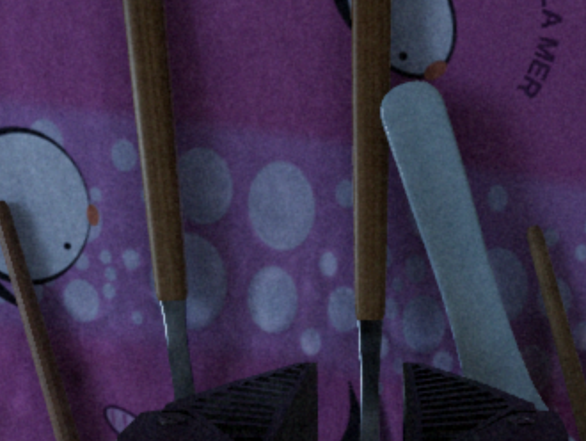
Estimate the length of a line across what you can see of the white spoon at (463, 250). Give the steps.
Physical size ≈ 1.5 cm
Edges: (429, 262), (484, 243)
Size in the image = √((484 − 429)² + (262 − 243)²) = 58 px
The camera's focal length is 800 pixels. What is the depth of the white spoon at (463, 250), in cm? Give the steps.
Depth = focal length × physical size / size in the image = 800 × 1.5 / 58 = 20.7 cm
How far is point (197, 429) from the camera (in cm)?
14.4
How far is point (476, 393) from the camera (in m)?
0.167
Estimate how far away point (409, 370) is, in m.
0.186
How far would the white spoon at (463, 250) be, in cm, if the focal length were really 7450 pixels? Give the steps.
Depth = focal length × physical size / size in the image = 7450 × 1.5 / 58 = 192.7 cm
